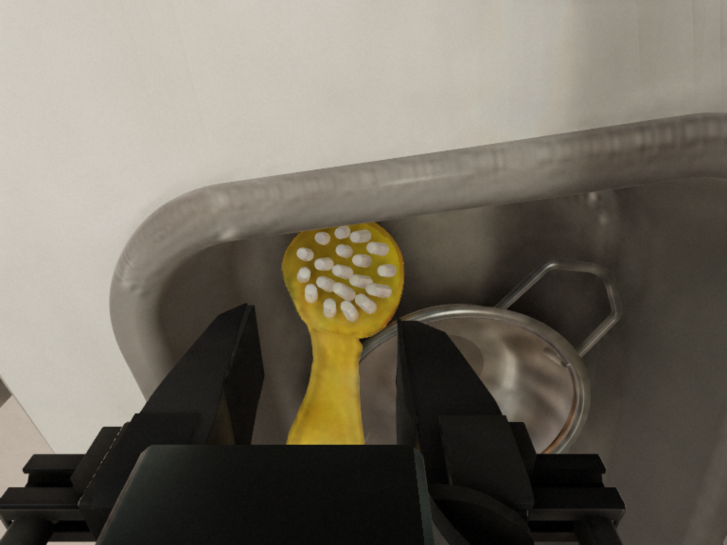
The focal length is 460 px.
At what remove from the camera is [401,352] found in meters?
0.10

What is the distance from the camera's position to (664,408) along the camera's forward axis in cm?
16.4

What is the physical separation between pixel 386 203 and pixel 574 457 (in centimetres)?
6.0

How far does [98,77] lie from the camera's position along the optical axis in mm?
94

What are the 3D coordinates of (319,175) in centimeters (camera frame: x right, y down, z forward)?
(-1.0, -2.1, 10.0)

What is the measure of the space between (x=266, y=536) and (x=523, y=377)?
0.580 feet

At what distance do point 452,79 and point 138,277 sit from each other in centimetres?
8.5

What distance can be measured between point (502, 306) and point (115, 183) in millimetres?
117

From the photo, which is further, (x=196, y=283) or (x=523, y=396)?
(x=523, y=396)

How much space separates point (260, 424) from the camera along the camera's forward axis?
18.2 cm

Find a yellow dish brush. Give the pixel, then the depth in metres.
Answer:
(360, 281), 0.143 metres

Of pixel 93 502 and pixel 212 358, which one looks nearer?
pixel 93 502

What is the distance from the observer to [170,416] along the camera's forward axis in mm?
75

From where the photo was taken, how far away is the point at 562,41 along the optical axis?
0.09 metres

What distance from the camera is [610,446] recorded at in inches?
8.24

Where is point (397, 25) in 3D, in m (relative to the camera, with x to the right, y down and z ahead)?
(0.007, -0.048, 0.089)

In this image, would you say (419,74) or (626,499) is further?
(626,499)

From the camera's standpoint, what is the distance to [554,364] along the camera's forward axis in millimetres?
177
